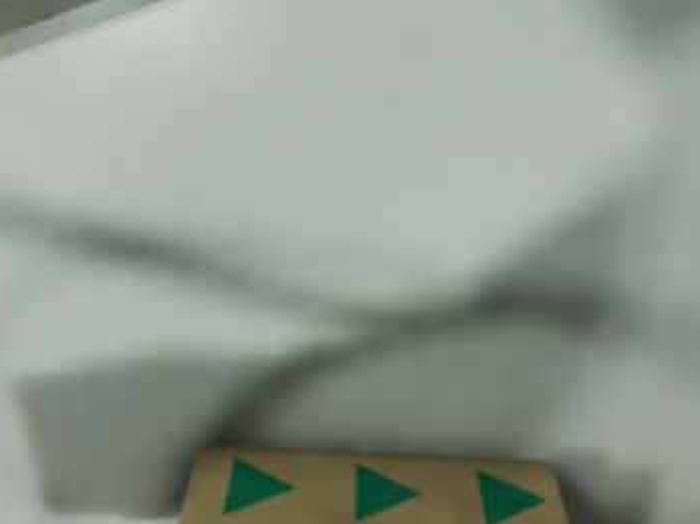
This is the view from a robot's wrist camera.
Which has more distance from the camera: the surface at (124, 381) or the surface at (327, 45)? I'd go with the surface at (124, 381).
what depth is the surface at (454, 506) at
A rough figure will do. It's roughly 0.11 m from the lens.
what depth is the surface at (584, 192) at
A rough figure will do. About 0.10 m.
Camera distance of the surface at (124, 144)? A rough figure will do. 0.10 m.
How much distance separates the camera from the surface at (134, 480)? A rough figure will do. Close to 0.13 m.
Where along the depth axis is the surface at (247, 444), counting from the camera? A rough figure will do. Approximately 0.12 m.
